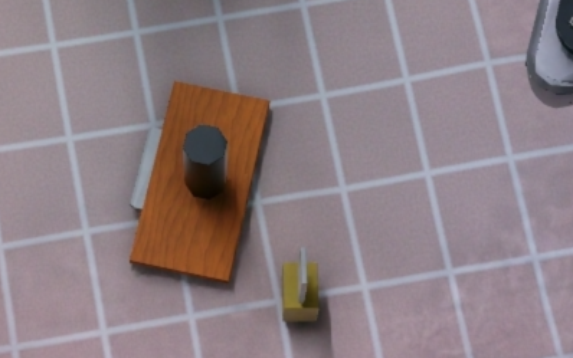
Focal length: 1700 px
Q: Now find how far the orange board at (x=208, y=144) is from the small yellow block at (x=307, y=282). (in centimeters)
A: 7.4 cm
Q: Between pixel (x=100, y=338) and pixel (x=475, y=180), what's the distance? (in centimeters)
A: 18.6 cm
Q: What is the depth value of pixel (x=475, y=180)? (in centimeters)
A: 78.4 cm
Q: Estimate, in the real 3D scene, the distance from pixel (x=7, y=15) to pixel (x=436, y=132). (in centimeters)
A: 21.0 cm
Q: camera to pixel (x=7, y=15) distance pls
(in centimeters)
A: 80.4 cm
